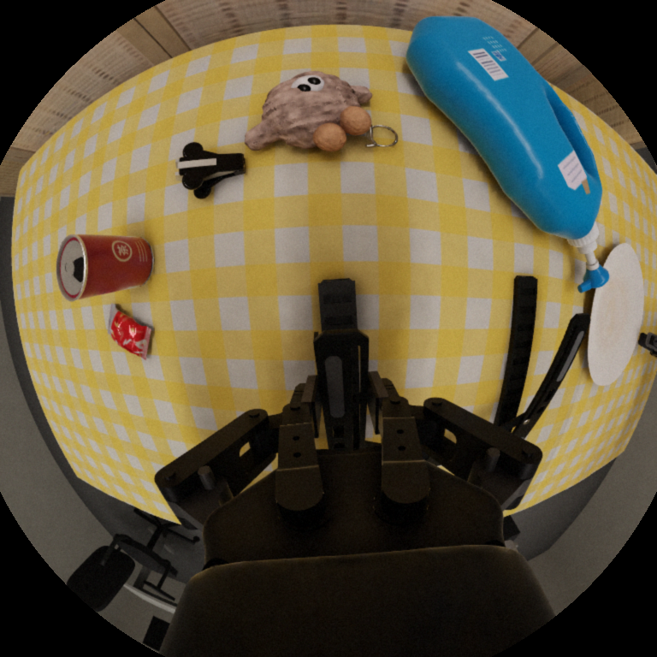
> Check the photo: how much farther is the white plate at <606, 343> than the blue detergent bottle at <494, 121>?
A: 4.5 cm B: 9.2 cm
B
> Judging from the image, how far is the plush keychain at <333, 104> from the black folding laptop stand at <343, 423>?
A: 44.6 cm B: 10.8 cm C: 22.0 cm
C
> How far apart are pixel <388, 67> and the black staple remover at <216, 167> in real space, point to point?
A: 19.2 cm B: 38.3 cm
A
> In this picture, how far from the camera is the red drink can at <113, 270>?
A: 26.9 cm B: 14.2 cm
B
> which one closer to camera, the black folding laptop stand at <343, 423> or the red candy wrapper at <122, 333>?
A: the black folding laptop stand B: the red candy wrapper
A
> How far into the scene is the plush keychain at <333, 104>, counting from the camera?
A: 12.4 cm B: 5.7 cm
A
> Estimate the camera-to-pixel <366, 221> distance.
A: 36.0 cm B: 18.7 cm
B
